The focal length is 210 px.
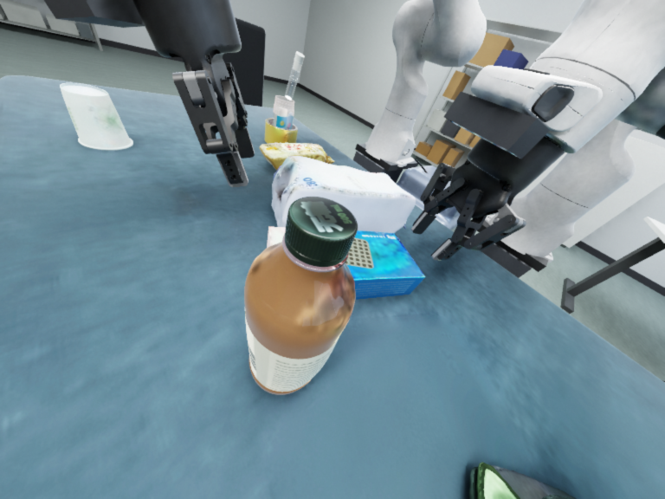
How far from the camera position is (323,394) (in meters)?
0.21

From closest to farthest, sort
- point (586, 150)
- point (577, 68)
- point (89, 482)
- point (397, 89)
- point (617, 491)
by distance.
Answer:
point (89, 482)
point (577, 68)
point (617, 491)
point (586, 150)
point (397, 89)

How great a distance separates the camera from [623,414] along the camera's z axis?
0.944ft

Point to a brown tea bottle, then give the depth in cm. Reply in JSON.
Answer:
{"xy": [293, 314], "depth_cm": 9.4}

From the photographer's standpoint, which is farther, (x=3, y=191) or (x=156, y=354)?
(x=3, y=191)

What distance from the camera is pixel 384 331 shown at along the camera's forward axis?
10.88 inches

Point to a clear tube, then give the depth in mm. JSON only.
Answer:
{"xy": [290, 86], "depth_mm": 520}

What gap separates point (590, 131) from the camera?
187 millimetres

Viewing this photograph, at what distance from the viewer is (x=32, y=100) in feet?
1.41

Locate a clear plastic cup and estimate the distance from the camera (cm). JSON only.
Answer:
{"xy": [284, 119], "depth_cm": 56.9}

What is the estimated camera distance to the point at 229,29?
182 mm

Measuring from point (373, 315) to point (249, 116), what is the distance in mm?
784

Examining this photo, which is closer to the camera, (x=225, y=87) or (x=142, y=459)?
(x=142, y=459)

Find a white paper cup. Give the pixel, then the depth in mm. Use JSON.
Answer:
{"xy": [95, 129], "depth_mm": 361}

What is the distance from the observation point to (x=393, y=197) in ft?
1.13

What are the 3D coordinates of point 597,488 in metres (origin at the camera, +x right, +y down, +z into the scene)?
(0.271, 0.245, 0.215)

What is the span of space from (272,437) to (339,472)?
0.06 metres

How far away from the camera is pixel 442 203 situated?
30.1 centimetres

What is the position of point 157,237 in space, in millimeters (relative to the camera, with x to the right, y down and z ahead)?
(-235, -16, 281)

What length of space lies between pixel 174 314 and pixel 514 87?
1.227ft

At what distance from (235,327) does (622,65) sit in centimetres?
40.2
